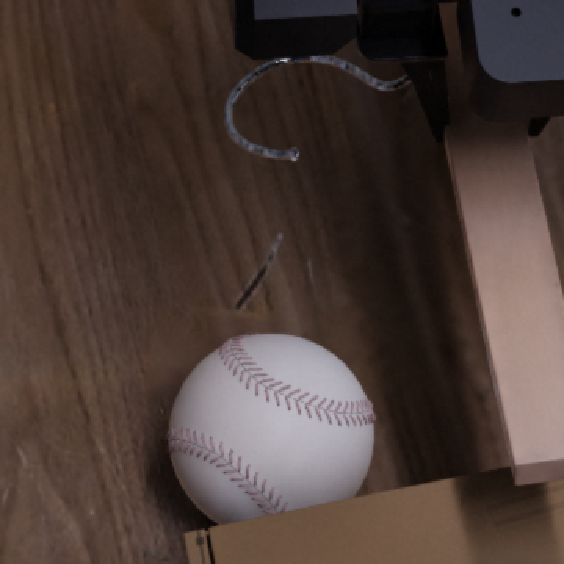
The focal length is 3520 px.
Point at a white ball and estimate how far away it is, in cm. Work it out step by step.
Location: (282, 397)
Opposite edges: (166, 443), (370, 401)
Size in the image = √((370 - 166)² + (443 - 401)²) = 208 px
Actual size ≈ 7.4 cm
Depth = focal length × actual size / size in the image = 3520 × 7.4 / 208 = 125.2 cm
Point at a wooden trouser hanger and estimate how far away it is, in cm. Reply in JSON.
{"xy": [535, 304], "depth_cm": 116.2}
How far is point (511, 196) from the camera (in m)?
1.192
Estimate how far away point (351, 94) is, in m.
1.392
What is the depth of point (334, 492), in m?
1.232
